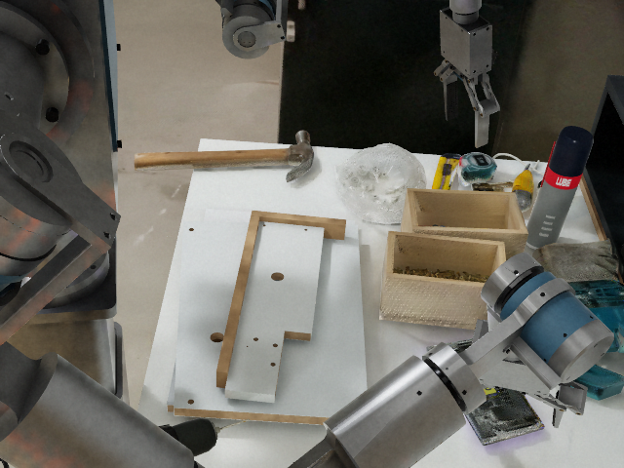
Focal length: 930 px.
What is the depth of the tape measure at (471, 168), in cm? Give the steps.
Physical size ≈ 6.7 cm
Edges: (457, 172), (496, 163)
Apparent size = √((496 − 457)² + (172 − 163)²) = 40 px
Depth = focal length × physical size ÷ apparent size = 930 × 6.7 ÷ 40 = 155.8 cm
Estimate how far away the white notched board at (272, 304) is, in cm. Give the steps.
Physical size ≈ 11.0 cm
Edges: (233, 296), (313, 314)
Apparent size = √((313 − 233)² + (314 − 296)²) = 82 px
Depth = focal length × physical size ÷ apparent size = 930 × 11.0 ÷ 82 = 124.8 cm
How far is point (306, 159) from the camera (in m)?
1.563
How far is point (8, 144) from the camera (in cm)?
50.9
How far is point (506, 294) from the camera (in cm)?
79.9
